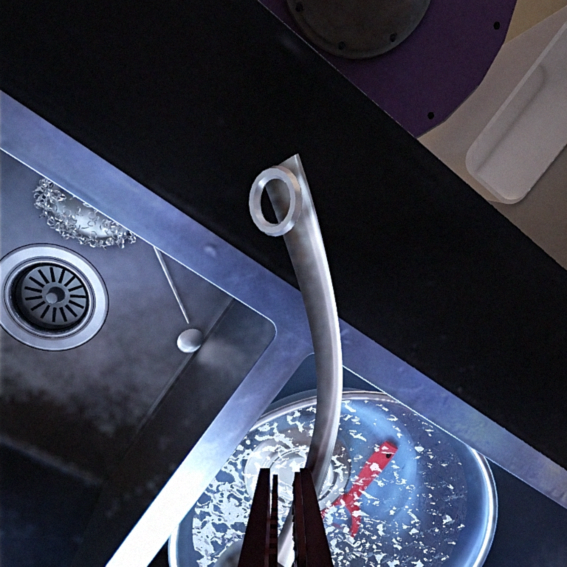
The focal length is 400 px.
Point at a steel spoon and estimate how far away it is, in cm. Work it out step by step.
Position in the image: (190, 337)
Opposite edges: (178, 340), (203, 340)
Apparent size = 203 - 178 = 25 px
Real size ~ 2.6 cm
Depth = focal length * real size / apparent size = 400 * 2.6 / 25 = 41.6 cm
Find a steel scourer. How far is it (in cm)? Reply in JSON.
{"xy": [65, 202], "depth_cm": 36.2}
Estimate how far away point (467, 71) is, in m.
0.700
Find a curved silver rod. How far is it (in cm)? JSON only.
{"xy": [298, 231], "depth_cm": 10.4}
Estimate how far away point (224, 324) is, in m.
0.393
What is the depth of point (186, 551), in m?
0.409
